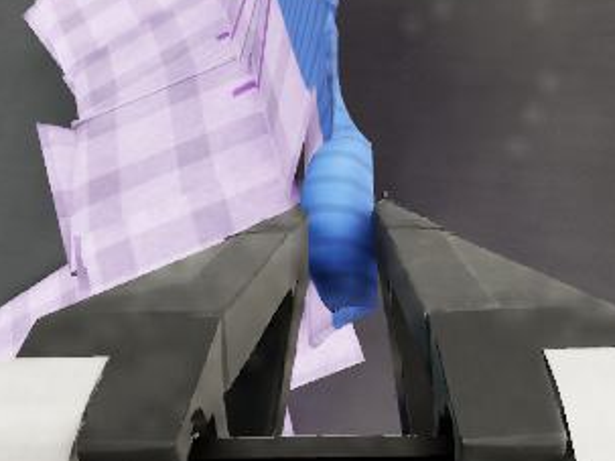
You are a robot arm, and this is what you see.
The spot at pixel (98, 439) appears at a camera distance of 8 cm.
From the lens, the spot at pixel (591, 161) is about 26 cm away.
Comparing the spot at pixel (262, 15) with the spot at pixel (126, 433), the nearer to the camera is the spot at pixel (126, 433).
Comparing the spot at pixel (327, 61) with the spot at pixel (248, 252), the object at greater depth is the spot at pixel (327, 61).
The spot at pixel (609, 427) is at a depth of 8 cm.
